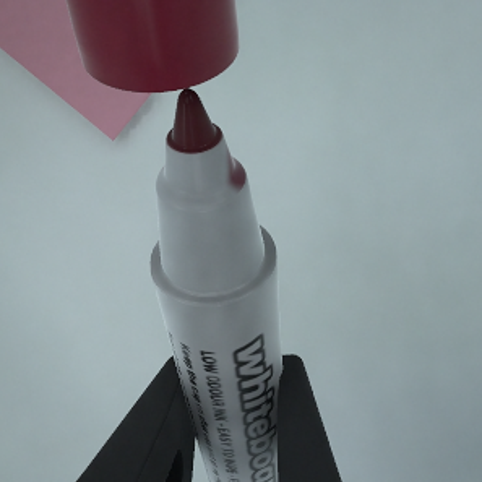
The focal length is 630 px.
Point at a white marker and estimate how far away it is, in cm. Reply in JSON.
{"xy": [216, 236], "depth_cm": 7.1}
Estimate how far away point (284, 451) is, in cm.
8.0
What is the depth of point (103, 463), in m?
0.078
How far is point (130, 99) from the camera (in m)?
0.235
